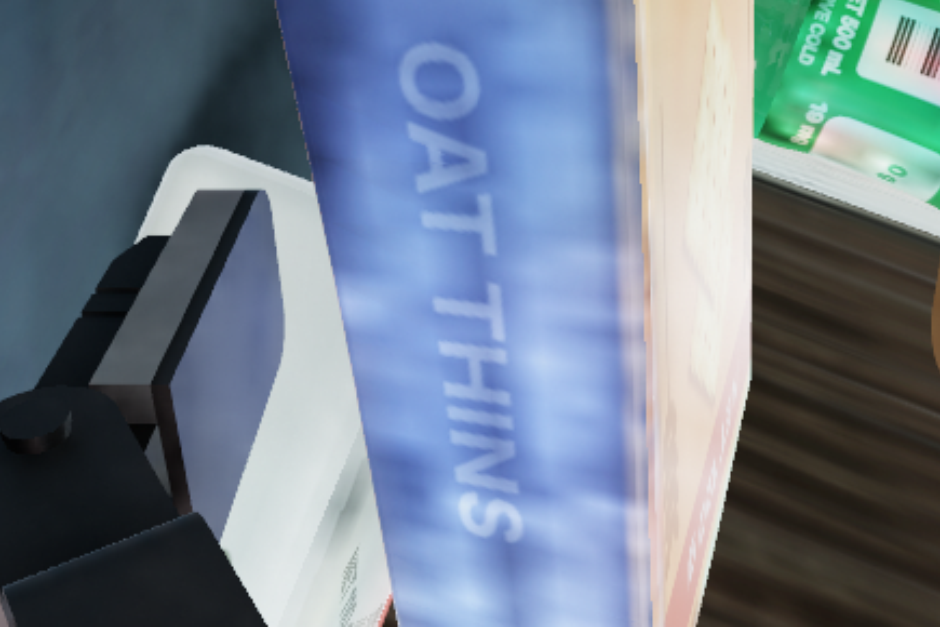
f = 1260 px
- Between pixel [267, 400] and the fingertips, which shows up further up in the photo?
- the fingertips
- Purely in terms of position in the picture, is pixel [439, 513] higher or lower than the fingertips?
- lower
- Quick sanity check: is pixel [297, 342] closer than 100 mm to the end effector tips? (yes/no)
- yes
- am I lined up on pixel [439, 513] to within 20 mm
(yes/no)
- no
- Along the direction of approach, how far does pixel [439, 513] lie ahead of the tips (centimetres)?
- 0.5 cm
